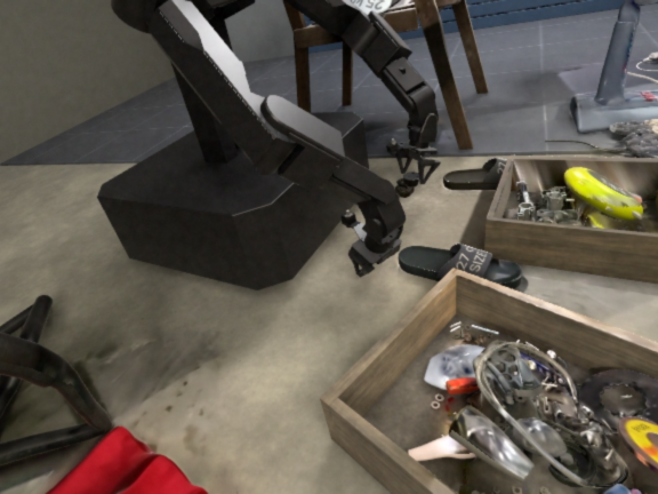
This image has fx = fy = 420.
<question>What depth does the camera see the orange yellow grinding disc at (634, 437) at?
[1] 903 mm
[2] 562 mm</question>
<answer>[2] 562 mm</answer>
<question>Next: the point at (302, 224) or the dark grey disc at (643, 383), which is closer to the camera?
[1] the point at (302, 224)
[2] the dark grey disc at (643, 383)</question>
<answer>[2] the dark grey disc at (643, 383)</answer>
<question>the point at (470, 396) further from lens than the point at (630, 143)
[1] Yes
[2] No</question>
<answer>[2] No</answer>
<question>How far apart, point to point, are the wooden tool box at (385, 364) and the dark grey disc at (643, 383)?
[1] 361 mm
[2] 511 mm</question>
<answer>[1] 361 mm</answer>
